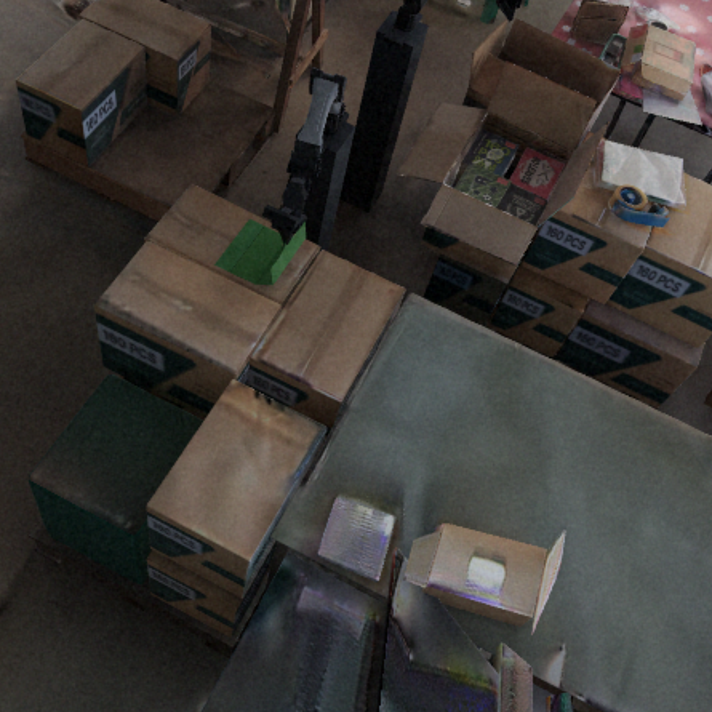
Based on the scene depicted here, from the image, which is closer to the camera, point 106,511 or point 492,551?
point 492,551

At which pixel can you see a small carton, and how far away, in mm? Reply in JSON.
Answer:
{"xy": [487, 573], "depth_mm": 1985}

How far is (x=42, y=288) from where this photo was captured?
10.495ft

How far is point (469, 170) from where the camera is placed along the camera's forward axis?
2984 millimetres

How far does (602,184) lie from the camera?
292.6 cm

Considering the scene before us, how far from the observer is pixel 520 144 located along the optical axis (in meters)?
3.109

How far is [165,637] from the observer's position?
2582 mm

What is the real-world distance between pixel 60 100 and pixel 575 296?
1.999 m

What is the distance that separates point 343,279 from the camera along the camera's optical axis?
8.186ft

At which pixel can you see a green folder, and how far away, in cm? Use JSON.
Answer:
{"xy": [247, 252], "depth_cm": 248.6}

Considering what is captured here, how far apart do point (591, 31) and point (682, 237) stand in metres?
0.947

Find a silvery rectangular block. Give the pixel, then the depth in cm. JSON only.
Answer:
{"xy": [356, 548], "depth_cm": 202.3}

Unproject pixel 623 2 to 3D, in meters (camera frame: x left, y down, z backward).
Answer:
(-1.047, -1.386, -3.483)

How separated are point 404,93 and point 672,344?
1.327m

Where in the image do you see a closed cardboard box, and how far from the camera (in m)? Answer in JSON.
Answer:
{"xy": [160, 21], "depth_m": 3.484}

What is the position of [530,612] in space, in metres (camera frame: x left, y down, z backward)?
(-0.399, 0.586, -1.947)

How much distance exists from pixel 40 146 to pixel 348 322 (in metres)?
1.748

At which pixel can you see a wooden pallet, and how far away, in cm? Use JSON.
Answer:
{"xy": [194, 151], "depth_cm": 352.4}

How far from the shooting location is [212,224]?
8.269ft

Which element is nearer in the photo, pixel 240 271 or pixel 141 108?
pixel 240 271

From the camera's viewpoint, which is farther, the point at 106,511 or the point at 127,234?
the point at 127,234

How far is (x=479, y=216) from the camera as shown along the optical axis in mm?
2793

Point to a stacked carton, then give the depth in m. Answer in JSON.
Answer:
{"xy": [269, 453], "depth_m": 2.158}
